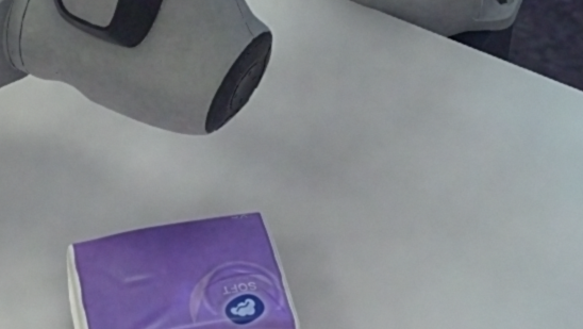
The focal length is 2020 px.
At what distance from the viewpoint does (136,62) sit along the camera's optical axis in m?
1.154

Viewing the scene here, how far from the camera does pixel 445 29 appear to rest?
4.800ft

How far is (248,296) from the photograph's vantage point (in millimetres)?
1186

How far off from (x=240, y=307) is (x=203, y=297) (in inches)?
0.90

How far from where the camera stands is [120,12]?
1.121m

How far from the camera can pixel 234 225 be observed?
1.225 m

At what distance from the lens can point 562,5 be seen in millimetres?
2578

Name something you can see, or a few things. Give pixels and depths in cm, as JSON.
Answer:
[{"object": "purple tissue pack", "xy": [173, 280], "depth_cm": 119.3}]

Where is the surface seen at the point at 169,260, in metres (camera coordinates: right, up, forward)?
(-0.073, -0.057, 1.203)

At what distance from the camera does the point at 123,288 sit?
1.191 metres

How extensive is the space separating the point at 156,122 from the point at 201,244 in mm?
83

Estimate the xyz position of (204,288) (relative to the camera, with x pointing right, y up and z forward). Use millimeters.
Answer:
(-51, -73, 1189)

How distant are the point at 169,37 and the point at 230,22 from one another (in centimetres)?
3.5

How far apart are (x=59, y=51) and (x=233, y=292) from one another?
17.4cm

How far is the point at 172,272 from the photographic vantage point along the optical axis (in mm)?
1198
